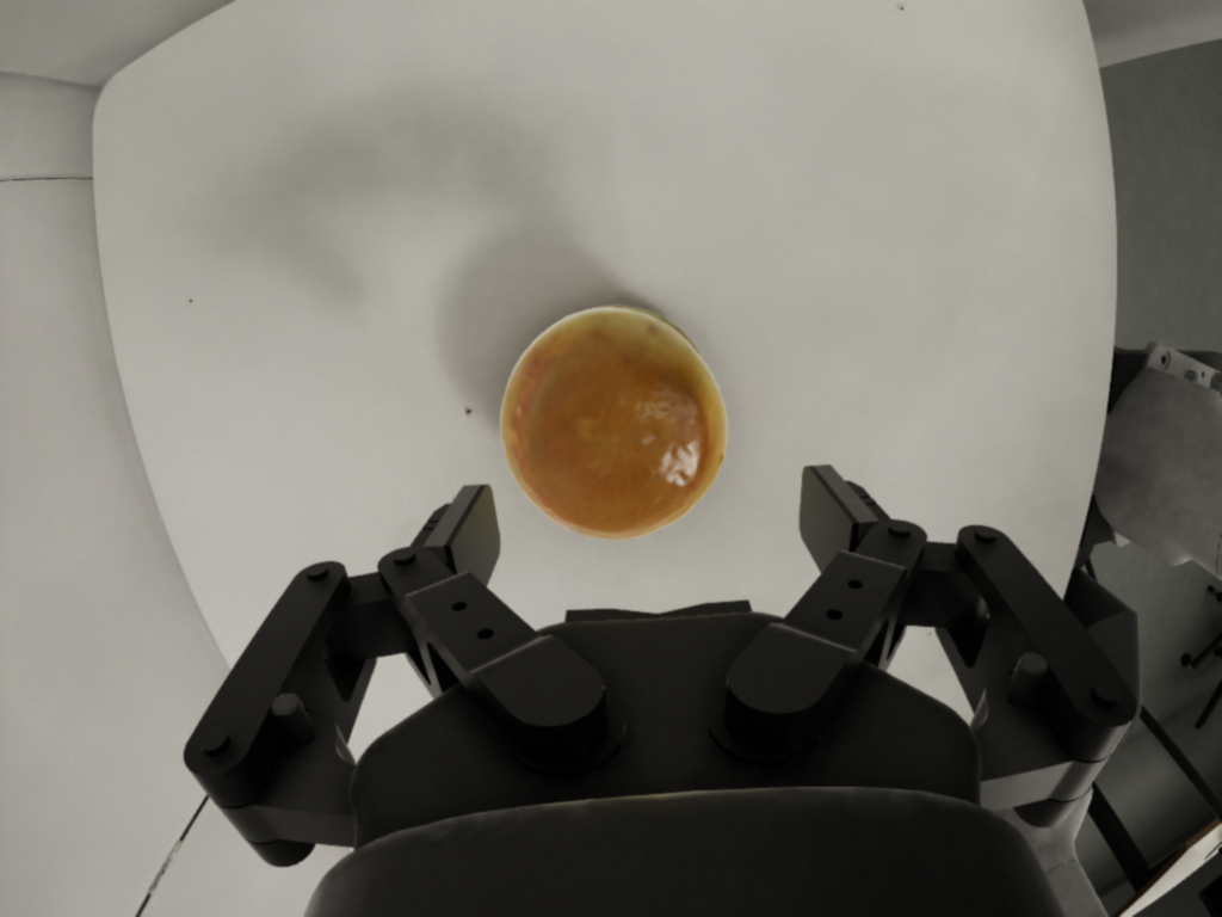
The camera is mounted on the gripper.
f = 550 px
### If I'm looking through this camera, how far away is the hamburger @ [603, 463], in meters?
0.183 meters

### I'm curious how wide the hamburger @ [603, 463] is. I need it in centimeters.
7.7 centimeters

